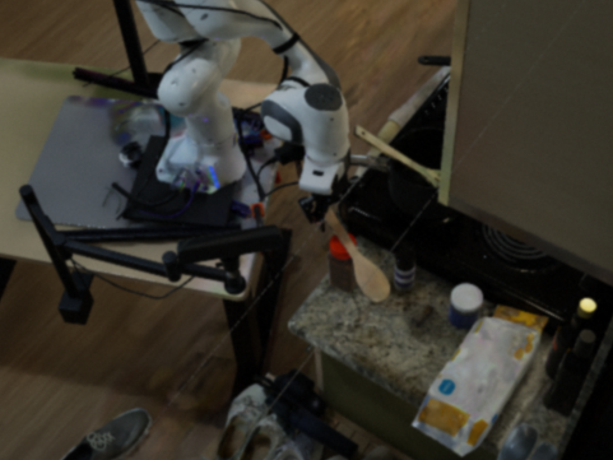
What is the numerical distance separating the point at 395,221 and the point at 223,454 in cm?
70.8

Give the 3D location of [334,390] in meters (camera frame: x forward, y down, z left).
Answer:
(2.208, 0.390, -0.068)

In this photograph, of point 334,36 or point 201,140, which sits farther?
point 334,36

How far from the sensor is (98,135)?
2373 mm

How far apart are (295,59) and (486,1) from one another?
28.88 inches

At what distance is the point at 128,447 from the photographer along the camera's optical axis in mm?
2673

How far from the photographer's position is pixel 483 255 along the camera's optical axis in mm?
1974

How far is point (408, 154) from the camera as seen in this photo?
2085mm

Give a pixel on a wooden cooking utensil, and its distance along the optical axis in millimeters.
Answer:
(380,284), 1832 millimeters

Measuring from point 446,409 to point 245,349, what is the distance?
3.100 feet

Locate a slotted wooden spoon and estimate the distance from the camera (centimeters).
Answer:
(370,140), 195.6 centimeters

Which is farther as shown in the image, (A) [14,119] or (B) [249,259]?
(A) [14,119]

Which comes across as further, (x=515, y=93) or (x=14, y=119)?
(x=14, y=119)

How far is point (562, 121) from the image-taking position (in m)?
1.130

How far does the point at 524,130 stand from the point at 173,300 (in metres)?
2.010

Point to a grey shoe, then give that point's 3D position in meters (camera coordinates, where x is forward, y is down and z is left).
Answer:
[106, 452], at (2.622, 0.649, 0.582)

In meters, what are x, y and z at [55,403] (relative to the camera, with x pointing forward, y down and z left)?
(2.817, 0.542, 0.786)

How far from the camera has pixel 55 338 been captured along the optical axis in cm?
295.7

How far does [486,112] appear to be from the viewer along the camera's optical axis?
120.1cm

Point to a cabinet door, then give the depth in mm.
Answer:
(461, 18), 1107 mm

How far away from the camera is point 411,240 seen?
6.566 ft
